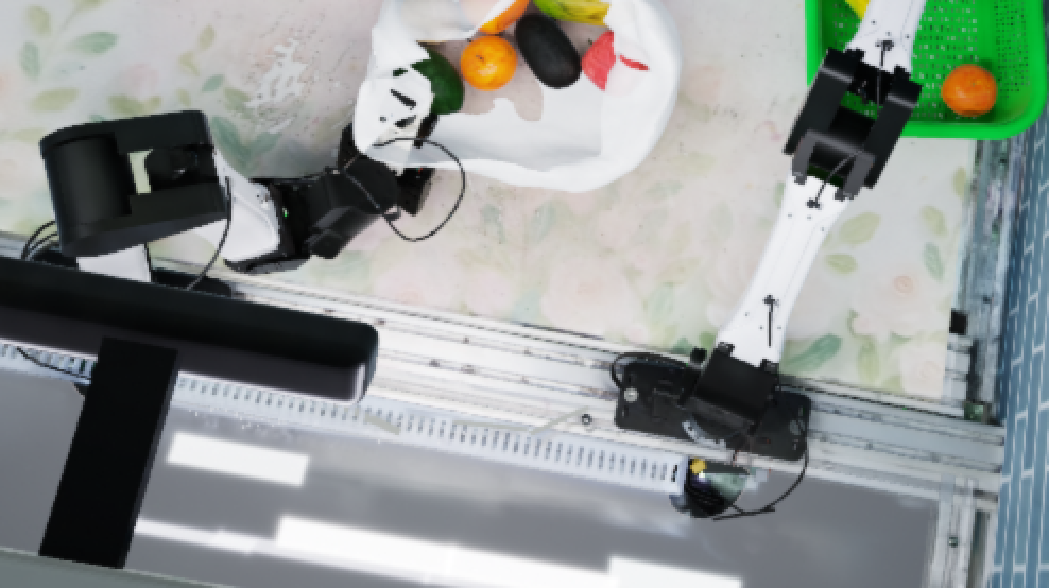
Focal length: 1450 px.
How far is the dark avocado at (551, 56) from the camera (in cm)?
158.6
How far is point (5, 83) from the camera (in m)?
1.540
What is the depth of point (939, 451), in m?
1.541
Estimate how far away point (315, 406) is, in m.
1.479
